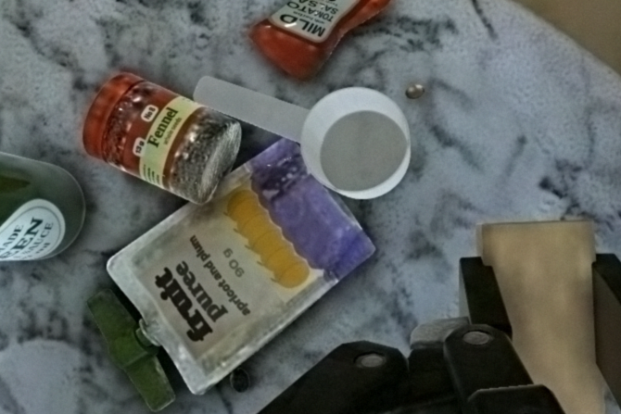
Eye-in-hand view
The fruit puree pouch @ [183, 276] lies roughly 8.5 in from the fingertips.
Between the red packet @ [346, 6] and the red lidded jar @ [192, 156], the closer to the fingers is the red lidded jar.
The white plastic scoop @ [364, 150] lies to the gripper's left.
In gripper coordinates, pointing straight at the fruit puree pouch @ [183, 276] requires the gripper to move down.
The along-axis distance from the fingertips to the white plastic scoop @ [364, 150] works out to 7.6 in.
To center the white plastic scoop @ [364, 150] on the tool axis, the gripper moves 1.9 in left and 0.4 in down.
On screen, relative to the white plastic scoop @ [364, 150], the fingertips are lower.
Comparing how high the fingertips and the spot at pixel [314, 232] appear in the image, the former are lower.
